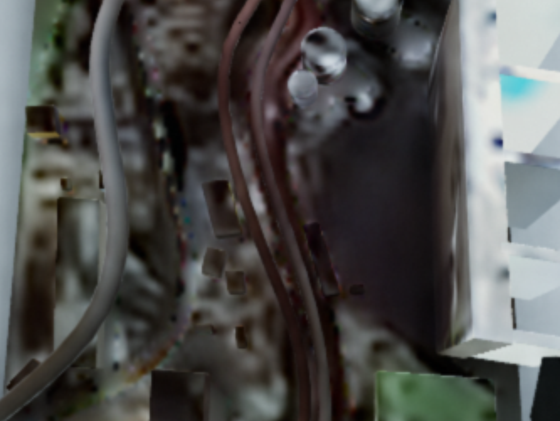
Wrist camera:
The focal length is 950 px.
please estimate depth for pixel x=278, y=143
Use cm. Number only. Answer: 14.9
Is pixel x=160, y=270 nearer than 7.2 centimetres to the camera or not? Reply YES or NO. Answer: NO
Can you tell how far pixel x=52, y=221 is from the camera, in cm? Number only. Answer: 14.6
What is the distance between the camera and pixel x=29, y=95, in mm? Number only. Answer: 150
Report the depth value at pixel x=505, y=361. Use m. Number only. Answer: 0.140
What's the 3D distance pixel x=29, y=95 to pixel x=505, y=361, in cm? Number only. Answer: 8.3
